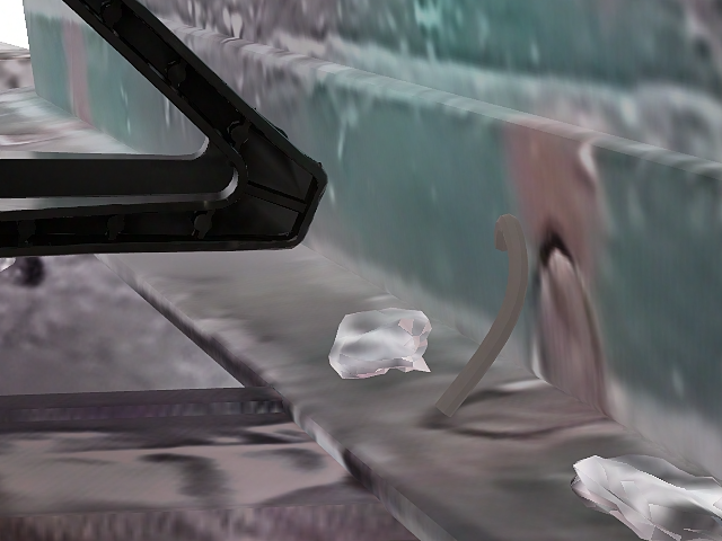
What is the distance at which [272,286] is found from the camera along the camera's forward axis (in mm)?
420

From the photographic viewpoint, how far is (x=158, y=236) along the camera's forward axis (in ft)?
1.01

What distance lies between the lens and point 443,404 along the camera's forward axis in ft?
0.98

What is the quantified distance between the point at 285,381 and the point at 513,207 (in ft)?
0.18

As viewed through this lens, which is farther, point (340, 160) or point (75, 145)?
point (75, 145)

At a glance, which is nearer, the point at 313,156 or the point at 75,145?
the point at 313,156

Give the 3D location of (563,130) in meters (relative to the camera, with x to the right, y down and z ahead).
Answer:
(0.032, -0.022, 0.306)

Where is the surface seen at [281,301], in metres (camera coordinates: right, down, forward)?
(-0.017, 0.007, 0.406)

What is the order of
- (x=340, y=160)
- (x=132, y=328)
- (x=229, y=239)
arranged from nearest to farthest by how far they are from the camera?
(x=229, y=239) → (x=340, y=160) → (x=132, y=328)

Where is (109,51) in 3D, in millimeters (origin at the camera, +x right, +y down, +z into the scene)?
(-82, -71, 630)

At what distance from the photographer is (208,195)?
0.31m

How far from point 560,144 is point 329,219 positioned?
131 mm

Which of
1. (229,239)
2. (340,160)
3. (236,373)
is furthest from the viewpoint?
(340,160)

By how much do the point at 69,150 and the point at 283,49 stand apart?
0.658ft

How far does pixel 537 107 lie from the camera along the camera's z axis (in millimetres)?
322

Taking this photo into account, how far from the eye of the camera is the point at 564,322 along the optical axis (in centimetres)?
31.4

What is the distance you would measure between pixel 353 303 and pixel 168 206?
0.327 feet

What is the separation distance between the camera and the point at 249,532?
292mm

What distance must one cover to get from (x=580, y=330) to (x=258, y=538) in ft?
0.20

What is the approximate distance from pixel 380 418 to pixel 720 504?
0.08 m

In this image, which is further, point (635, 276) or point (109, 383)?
point (109, 383)

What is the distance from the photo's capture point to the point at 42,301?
94.2cm

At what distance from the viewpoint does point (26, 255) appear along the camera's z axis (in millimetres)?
296
